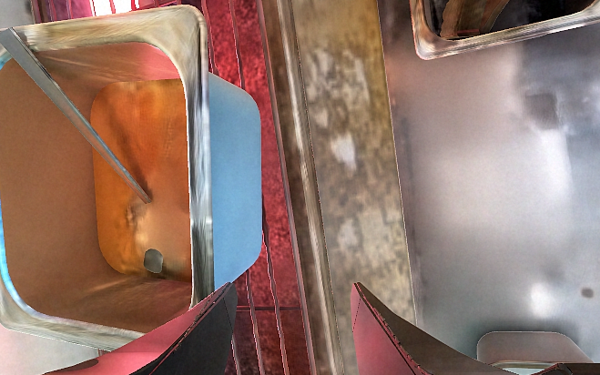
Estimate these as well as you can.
The spoon at (37,73) sits 20 cm from the camera.
From the lens, point (204,311) is about 11 cm away.
Measured from the camera, the closer of point (17,78) and point (468,140) is point (17,78).
Point (566,19) is at a depth of 31 cm.
